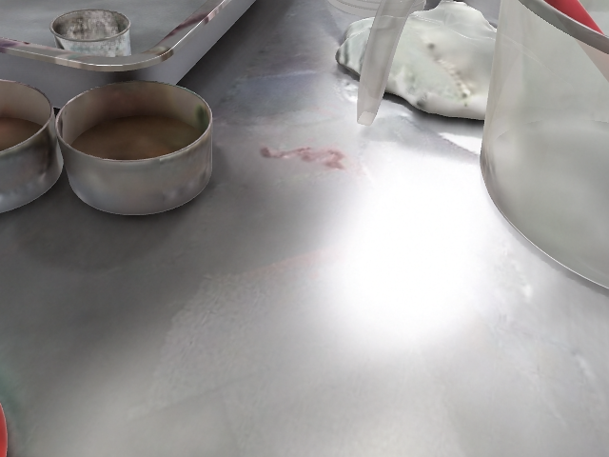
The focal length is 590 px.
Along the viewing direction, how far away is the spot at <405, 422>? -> 186 millimetres, roughly.
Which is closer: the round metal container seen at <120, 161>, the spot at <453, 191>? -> The round metal container seen at <120, 161> sits closer.
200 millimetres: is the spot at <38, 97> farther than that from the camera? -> yes
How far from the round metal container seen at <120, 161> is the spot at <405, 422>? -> Estimated: 141 millimetres.
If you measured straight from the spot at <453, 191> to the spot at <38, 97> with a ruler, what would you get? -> Roughly 195 millimetres in a straight line.
